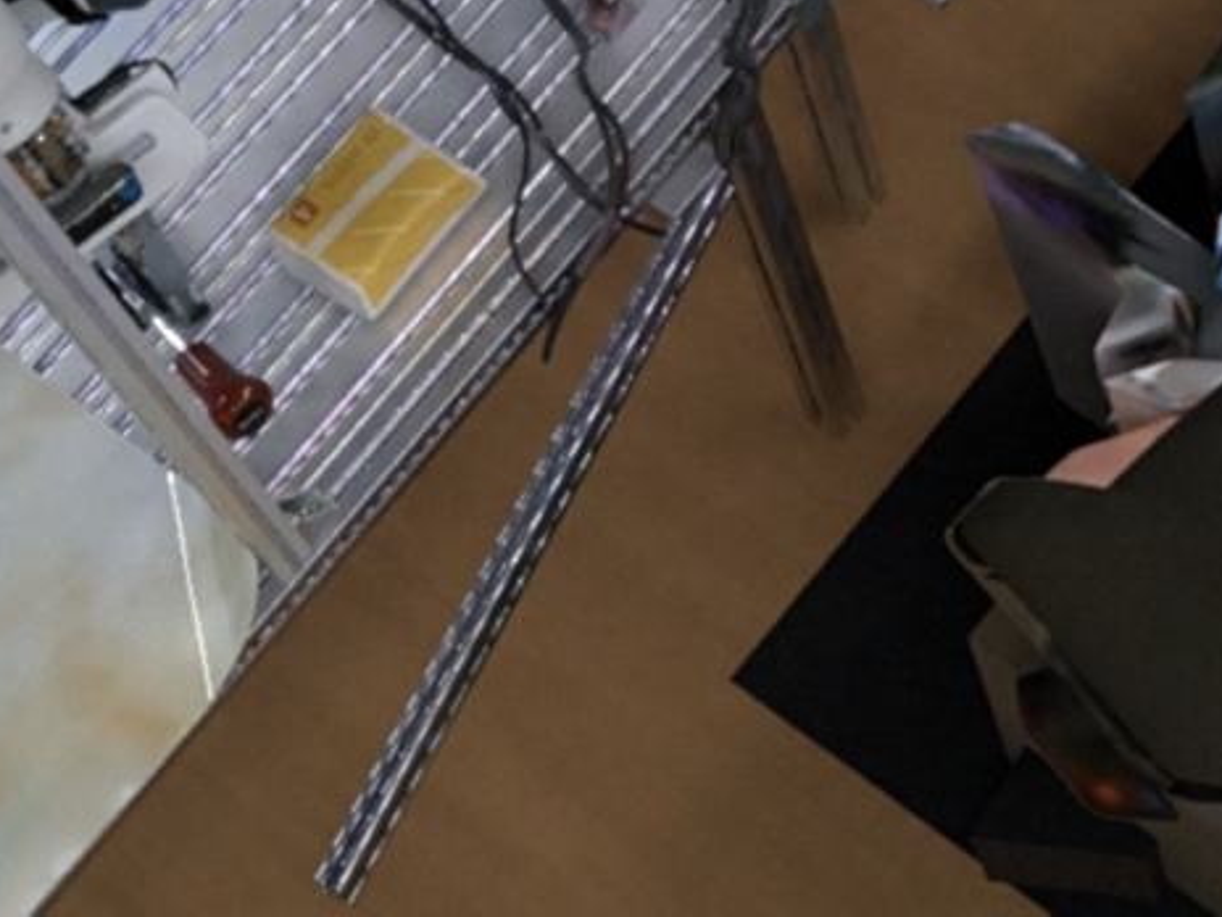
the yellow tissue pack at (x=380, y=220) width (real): 0.13 m
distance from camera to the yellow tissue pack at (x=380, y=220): 2.50 m
